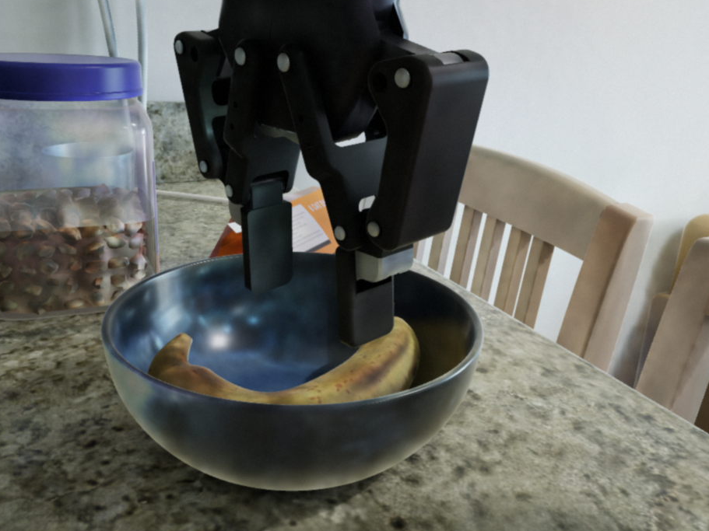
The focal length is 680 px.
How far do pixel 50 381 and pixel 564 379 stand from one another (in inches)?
12.05

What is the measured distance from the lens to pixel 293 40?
21.7 cm

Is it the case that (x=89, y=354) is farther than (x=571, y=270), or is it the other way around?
(x=571, y=270)

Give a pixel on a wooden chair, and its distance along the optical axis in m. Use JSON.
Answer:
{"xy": [601, 250], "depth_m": 0.570}

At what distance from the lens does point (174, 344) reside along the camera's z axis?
1.030 feet

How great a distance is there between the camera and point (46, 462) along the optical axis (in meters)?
0.318

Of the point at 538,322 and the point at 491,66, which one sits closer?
the point at 491,66

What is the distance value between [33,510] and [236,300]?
0.529 feet

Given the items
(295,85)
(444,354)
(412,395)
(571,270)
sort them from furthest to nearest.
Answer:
(571,270)
(444,354)
(412,395)
(295,85)

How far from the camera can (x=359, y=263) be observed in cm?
22.6

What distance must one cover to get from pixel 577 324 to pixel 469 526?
1.085 feet

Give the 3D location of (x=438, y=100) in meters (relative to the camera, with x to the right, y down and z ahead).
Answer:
(0.023, -0.045, 0.182)

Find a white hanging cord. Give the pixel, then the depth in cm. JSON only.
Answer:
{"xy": [142, 21], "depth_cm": 76.8}

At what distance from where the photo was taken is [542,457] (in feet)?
1.122

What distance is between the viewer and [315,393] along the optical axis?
30.6cm

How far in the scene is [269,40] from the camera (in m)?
0.227

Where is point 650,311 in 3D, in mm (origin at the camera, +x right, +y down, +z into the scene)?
(612, 95, 1398)

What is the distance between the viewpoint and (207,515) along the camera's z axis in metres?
0.290

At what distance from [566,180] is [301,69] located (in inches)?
19.27
